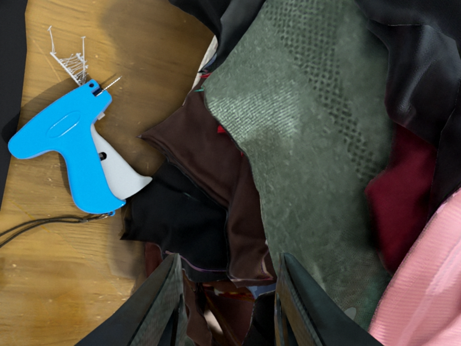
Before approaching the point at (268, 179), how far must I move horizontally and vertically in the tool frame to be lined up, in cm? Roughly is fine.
3 centimeters to the right, 3 centimeters down.
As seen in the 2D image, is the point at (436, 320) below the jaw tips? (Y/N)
Y.
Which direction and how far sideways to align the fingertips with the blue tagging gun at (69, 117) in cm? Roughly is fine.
16 centimeters to the left.
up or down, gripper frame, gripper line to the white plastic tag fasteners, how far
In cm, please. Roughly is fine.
3 centimeters up.
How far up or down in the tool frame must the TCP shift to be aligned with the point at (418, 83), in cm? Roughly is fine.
4 centimeters up.
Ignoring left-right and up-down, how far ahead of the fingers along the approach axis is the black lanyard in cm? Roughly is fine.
About 19 centimeters.
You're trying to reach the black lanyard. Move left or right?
Left.
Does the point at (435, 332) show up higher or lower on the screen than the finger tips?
Lower.
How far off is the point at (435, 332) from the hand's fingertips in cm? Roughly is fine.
About 15 centimeters.
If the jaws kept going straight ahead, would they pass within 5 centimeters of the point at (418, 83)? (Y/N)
N.
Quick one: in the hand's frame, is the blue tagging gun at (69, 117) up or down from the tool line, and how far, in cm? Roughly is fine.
2 centimeters down.
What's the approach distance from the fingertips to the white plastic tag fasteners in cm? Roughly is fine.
About 24 centimeters.
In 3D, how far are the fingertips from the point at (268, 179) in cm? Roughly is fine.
About 12 centimeters.
